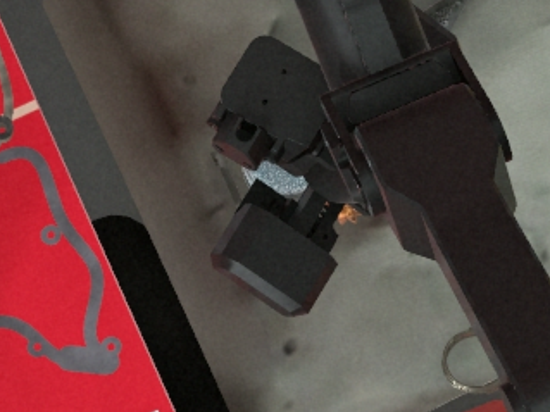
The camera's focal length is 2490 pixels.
For the spot at pixel <287, 140> versus the coil spring at <483, 388>, closer to the camera is the spot at pixel <287, 140>.
In this image, the depth of the spot at pixel <462, 385> is roughly 1.6 metres.
From the viewpoint of this photo, the spot at pixel <90, 400> is 1.5 metres away.
The distance of the spot at pixel <462, 385> from the spot at pixel <73, 192> is about 0.3 metres.
The distance from the camera to the spot at pixel <73, 192> comes out to 1.6 metres.
